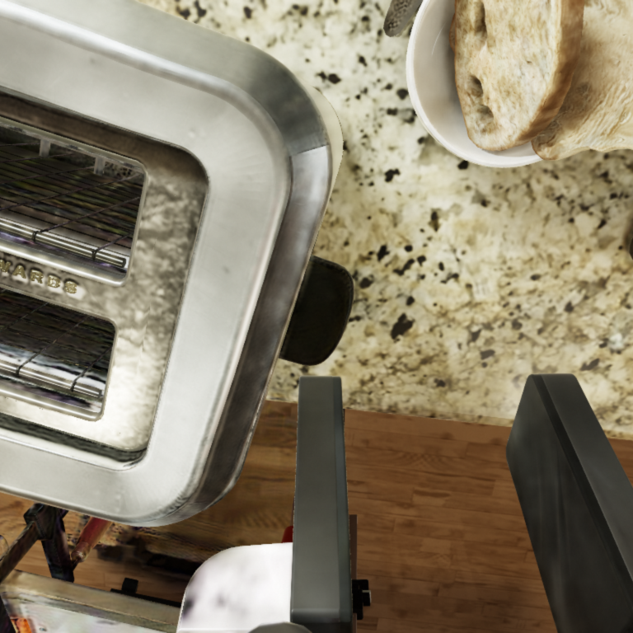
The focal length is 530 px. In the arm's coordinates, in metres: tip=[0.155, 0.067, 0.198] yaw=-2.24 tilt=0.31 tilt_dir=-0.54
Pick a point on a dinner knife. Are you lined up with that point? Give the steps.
Dinner knife: at (397, 11)
Going straight down, the gripper lands at: (371, 199)
Error right in the picture ≈ 0.011 m
Error up in the picture ≈ 0.110 m
Picture right, in the arm's axes = (cos(yaw), sin(yaw)) = (cos(-2.24), sin(-2.24)) = (-0.620, -0.784)
Picture up, in the arm's axes = (-sin(yaw), cos(yaw)) = (0.784, -0.620)
Move = error right × picture right + error up × picture up = 0.011 × (-0.620, -0.784) + 0.110 × (0.784, -0.620) = (0.079, -0.077) m
Target = tip + move = (0.155, 0.067) + (0.079, -0.077) = (0.234, -0.010) m
Distance to move = √(0.079² + (-0.077)²) = 0.110 m
Lined up (within 0.02 m)? 0.110 ≥ 0.02, so no
